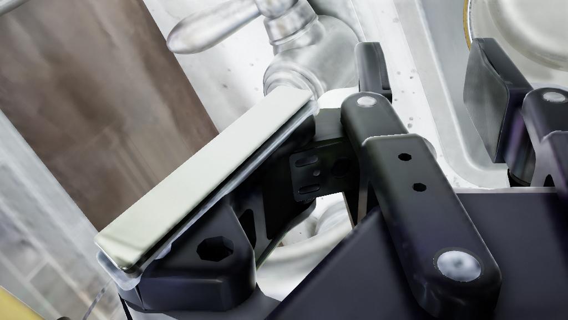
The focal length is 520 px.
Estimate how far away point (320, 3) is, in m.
0.296
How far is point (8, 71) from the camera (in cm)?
29.0
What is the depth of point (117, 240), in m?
0.081
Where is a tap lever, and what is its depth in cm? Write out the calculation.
Location: (194, 36)
Edge pixels: (168, 34), (313, 10)
Size in pixels = √((313 − 168)² + (34 − 10)²) = 147 px
True size ≈ 8.0 cm
Depth = focal length × true size ÷ size in pixels = 520 × 8.0 ÷ 147 = 28.3 cm
